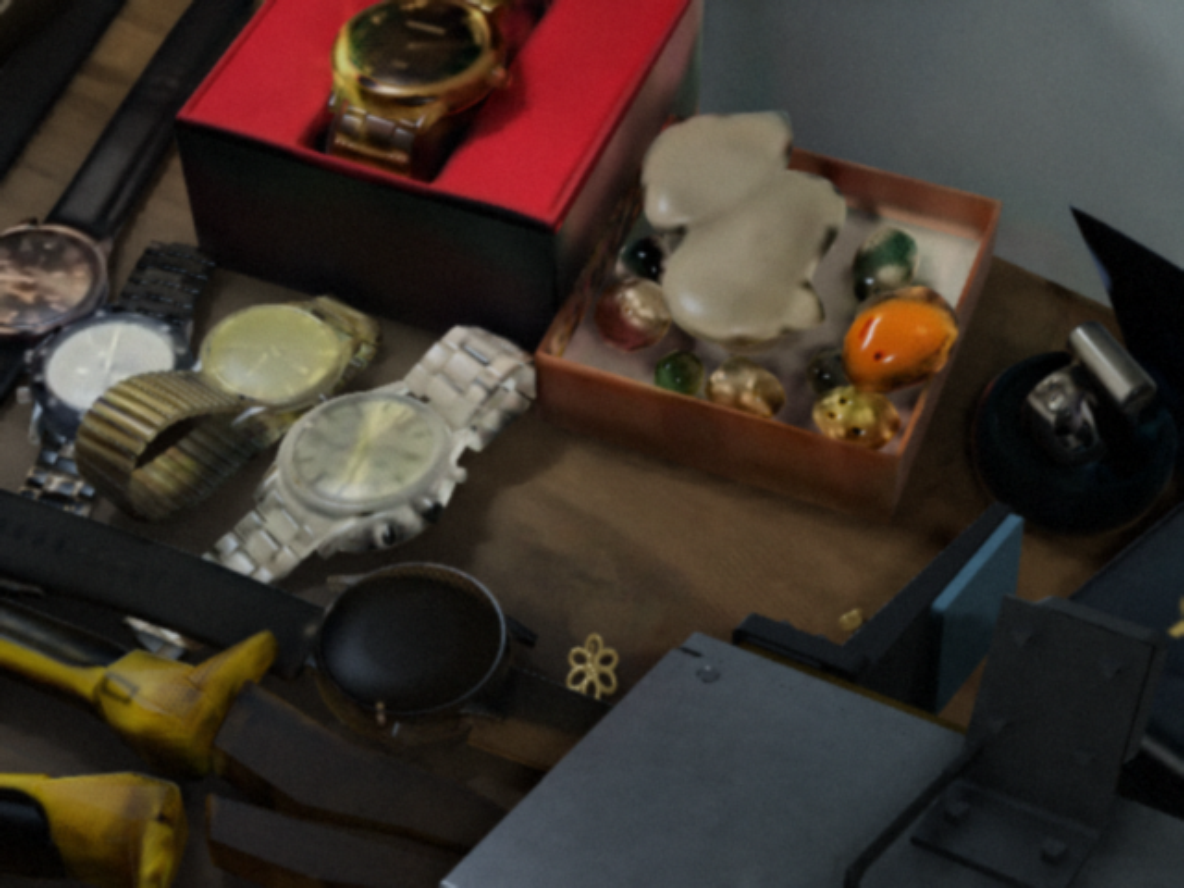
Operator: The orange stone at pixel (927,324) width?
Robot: 22 millimetres
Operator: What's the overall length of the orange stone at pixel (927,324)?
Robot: 32 millimetres
